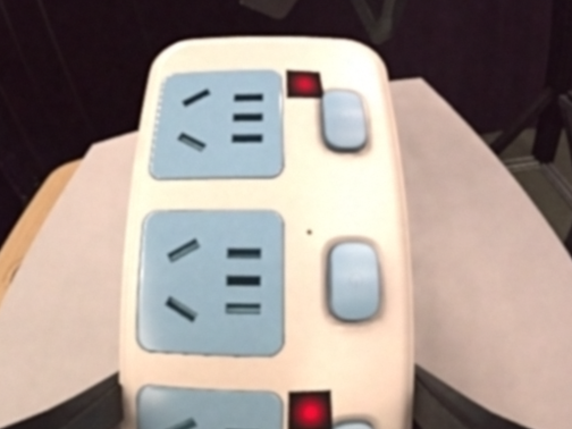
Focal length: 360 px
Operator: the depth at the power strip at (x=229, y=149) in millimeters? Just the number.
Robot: 88
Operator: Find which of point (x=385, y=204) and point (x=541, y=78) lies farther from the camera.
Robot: point (x=541, y=78)
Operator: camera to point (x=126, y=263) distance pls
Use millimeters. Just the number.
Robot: 80
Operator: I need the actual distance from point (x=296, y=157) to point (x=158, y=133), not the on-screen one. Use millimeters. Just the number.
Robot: 37
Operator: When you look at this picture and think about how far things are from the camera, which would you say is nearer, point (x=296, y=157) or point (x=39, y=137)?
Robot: point (x=296, y=157)
